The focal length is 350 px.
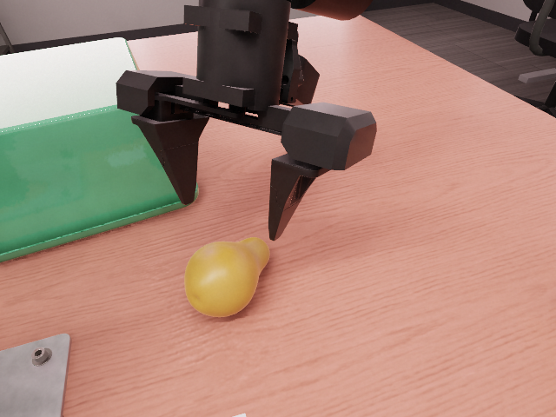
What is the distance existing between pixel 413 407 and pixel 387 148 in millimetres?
343

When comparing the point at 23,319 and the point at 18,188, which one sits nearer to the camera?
the point at 23,319

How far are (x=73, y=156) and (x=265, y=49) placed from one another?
0.25 meters

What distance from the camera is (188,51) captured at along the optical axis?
2.747 feet

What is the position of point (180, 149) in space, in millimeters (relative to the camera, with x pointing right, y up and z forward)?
(-77, 46, 279)

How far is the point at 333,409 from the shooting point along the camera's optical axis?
25.8 centimetres

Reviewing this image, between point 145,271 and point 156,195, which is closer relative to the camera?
point 145,271

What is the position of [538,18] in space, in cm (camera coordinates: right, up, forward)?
(109.6, 80.0, 149.0)

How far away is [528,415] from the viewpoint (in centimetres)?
25.0

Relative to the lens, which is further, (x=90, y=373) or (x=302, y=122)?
(x=90, y=373)

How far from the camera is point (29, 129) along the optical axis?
0.33 metres

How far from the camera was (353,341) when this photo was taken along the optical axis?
0.29m

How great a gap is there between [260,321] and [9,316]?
231 mm

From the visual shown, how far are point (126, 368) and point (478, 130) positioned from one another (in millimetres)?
548

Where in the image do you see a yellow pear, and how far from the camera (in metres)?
[234,268], 0.283 metres

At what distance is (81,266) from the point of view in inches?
14.40

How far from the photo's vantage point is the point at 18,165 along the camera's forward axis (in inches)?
13.39

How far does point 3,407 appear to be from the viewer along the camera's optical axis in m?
0.26
